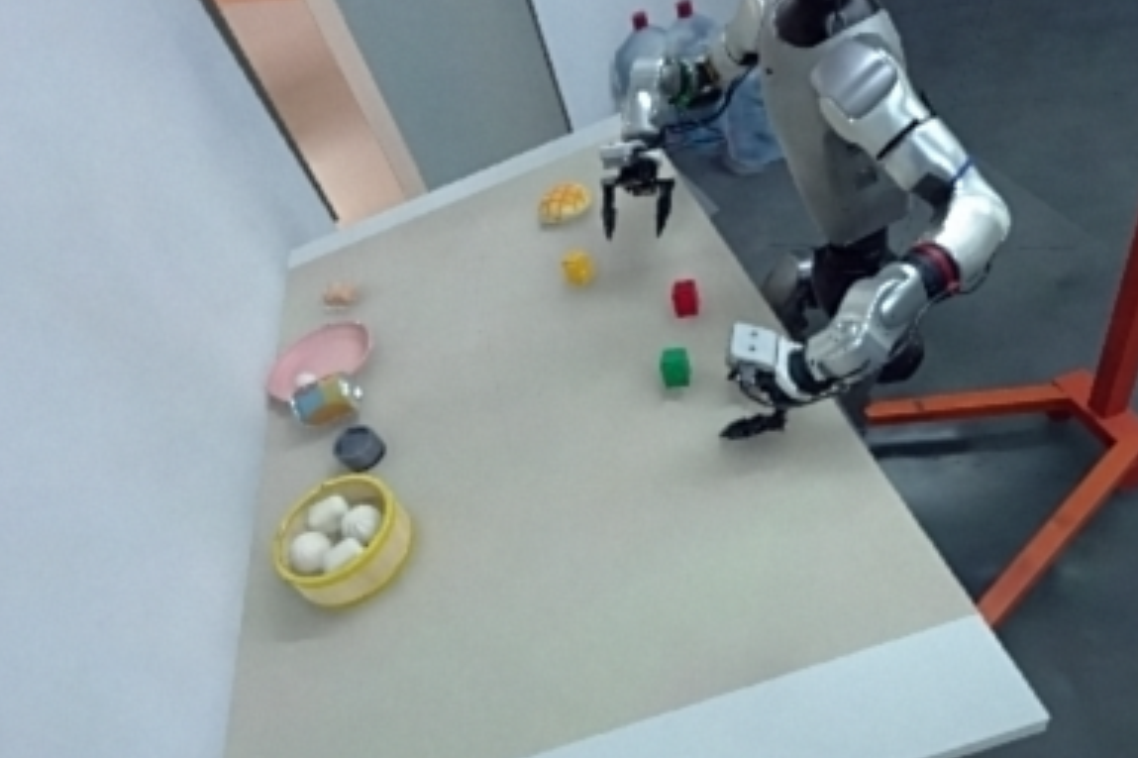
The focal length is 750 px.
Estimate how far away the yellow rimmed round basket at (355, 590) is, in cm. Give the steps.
True size ≈ 15.5 cm
Edge pixels: (298, 588), (391, 495)
Size in pixels = √((391 - 298)² + (588 - 495)²) = 132 px
Distance = focal length · true size / size in pixels = 750 · 15.5 / 132 = 88.1 cm
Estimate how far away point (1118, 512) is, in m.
1.535
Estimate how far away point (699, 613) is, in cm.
77.6
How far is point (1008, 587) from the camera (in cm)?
137.4
